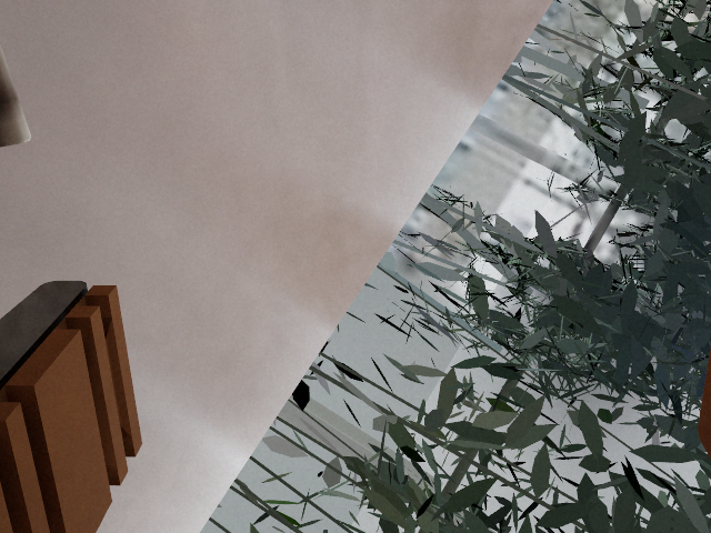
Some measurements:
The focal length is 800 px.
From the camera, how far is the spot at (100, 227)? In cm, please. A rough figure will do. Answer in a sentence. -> Looking through the camera, the spot at (100, 227) is about 35 cm away.
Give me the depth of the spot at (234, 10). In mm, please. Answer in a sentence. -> The spot at (234, 10) sits 356 mm from the camera.
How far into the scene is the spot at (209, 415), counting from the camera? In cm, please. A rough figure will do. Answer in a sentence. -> The range from the camera to the spot at (209, 415) is 70 cm.
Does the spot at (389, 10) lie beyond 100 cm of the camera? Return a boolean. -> False
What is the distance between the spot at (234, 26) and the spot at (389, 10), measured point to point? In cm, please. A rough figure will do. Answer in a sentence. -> The Euclidean distance from the spot at (234, 26) to the spot at (389, 10) measures 21 cm.
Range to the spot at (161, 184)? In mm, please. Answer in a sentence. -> The distance from the camera to the spot at (161, 184) is 384 mm.
